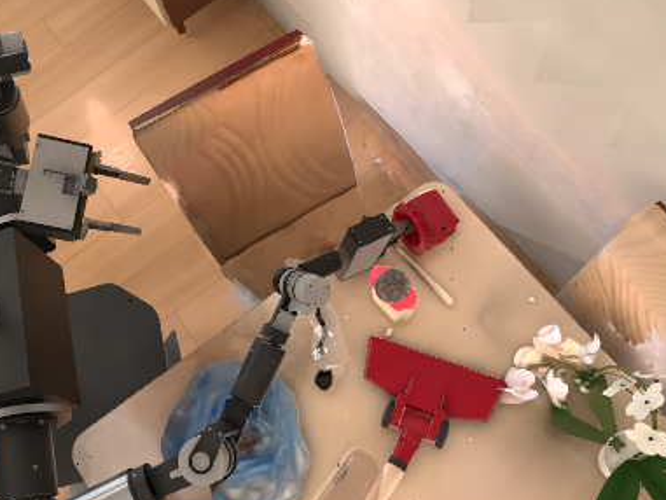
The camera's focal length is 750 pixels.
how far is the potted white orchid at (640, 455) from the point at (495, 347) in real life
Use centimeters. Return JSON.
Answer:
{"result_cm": 30}
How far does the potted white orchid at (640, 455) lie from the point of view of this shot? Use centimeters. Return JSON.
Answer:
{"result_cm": 130}
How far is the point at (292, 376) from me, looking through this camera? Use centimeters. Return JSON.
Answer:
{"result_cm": 150}
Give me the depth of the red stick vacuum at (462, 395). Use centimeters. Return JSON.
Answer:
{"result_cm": 143}
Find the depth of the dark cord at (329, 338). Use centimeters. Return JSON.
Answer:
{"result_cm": 149}
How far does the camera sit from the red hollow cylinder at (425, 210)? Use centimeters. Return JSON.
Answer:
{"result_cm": 152}
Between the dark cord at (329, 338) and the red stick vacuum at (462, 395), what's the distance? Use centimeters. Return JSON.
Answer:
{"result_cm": 26}
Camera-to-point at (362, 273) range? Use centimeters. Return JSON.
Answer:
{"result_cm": 156}
